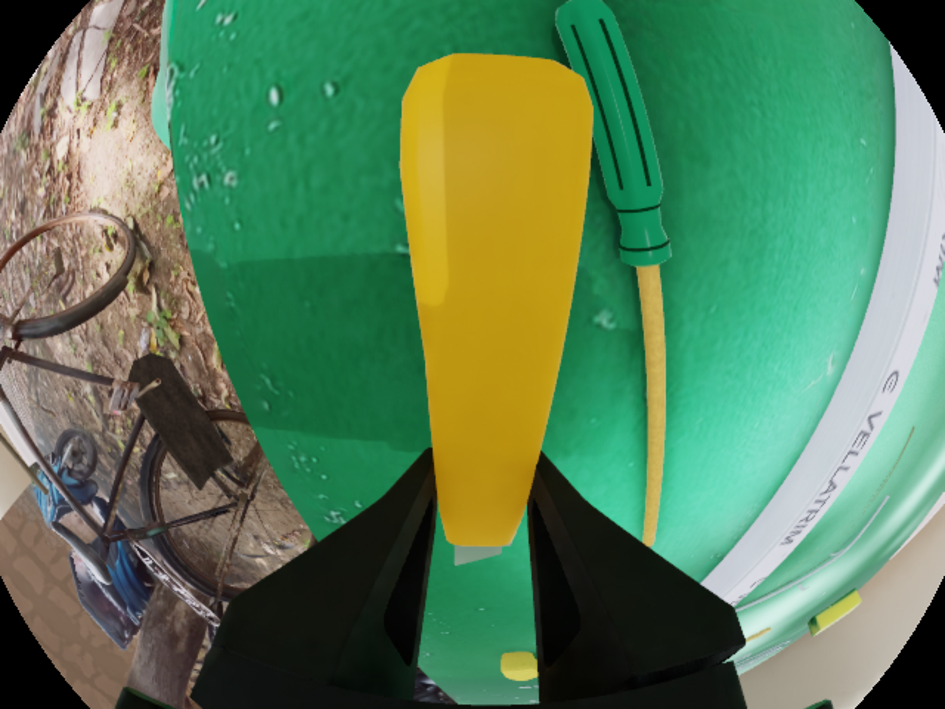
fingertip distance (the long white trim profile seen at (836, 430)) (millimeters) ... 209
